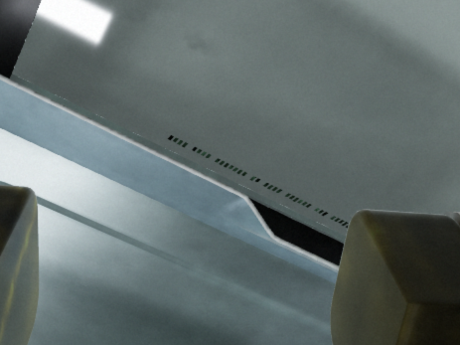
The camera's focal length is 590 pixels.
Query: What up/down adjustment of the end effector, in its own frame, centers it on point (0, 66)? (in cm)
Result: down: 2.7 cm
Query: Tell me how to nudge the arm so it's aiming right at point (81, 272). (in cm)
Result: left: 3.7 cm; down: 8.8 cm
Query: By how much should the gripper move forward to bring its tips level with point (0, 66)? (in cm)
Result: approximately 15.9 cm
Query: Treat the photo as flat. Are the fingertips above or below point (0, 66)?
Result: below
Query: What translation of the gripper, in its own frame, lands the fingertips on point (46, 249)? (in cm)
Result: left: 4.8 cm; down: 7.7 cm; forward: 11.4 cm
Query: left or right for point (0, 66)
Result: left
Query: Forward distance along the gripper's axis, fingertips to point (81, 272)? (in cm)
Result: approximately 11.6 cm
